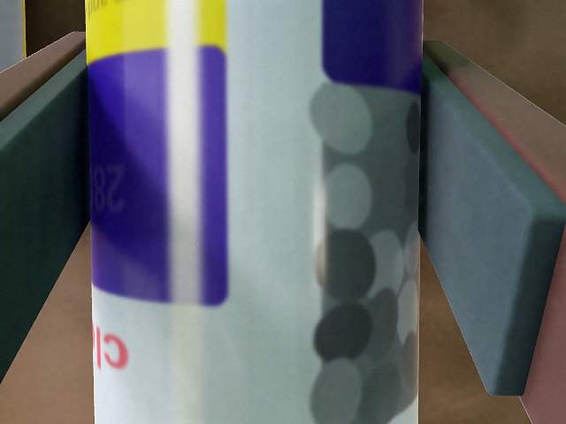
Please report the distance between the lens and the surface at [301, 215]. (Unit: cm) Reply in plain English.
Estimated at 7.5 centimeters.
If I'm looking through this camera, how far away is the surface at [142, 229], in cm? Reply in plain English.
Its depth is about 7.8 centimeters.
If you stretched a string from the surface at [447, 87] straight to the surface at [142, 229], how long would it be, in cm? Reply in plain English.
Roughly 4.1 centimeters.
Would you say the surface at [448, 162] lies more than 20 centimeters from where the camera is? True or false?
false
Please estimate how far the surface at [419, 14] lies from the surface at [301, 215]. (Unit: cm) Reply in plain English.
Close to 3.3 centimeters.
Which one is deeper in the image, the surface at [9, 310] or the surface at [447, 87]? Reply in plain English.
Probably the surface at [447, 87].
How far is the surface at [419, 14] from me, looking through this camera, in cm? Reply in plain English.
I'd estimate 8.7 centimeters.
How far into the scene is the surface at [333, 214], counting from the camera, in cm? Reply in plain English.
The surface at [333, 214] sits about 7.6 centimeters away.
